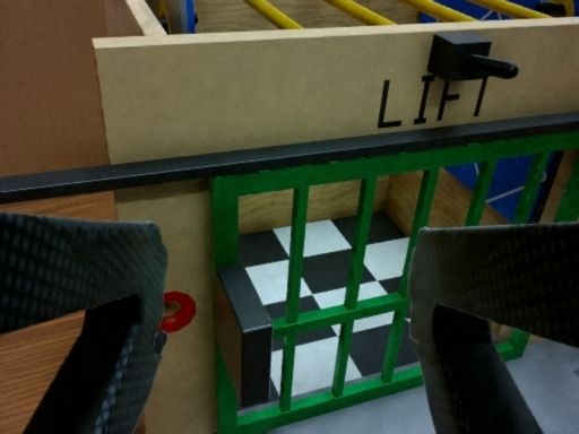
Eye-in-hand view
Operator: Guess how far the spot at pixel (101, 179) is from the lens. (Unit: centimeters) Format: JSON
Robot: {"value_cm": 15.2}
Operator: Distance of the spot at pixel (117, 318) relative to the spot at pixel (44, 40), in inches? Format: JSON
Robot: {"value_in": 16.2}
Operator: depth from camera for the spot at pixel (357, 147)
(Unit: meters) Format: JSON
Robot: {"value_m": 0.177}
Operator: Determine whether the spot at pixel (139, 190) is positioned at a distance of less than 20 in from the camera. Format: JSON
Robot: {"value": true}
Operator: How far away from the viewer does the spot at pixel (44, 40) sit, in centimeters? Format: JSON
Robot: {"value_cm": 42.2}
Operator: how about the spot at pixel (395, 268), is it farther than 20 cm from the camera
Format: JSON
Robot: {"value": true}
